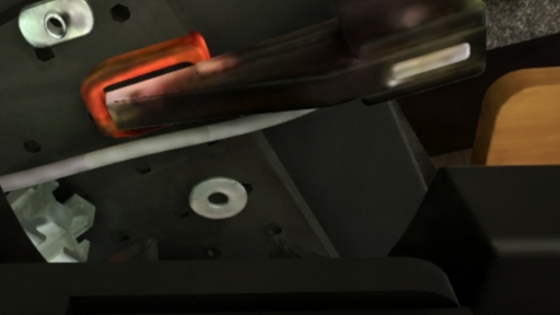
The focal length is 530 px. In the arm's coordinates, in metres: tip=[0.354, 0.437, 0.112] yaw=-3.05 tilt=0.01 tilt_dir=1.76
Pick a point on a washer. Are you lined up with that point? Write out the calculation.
Washer: at (235, 188)
Going straight down, the gripper lands at: (212, 190)
Error right in the image ≈ 0.008 m
Error up in the image ≈ 0.000 m
Image right, in the arm's axes = (cos(yaw), sin(yaw)) = (cos(-3.05), sin(-3.05)) = (-0.996, -0.091)
Image up, in the arm's axes = (-sin(yaw), cos(yaw)) = (0.091, -0.996)
Move = error right × image right + error up × image up = 0.008 × (-0.996, -0.091) + 0.000 × (0.091, -0.996) = (-0.008, -0.001) m
New position = tip + move = (0.354, 0.437) + (-0.008, -0.001) = (0.346, 0.436) m
Distance to move = √((-0.008)² + (-0.001)²) = 0.008 m
Lined up (within 0.02 m)? 0.008 < 0.02, so yes
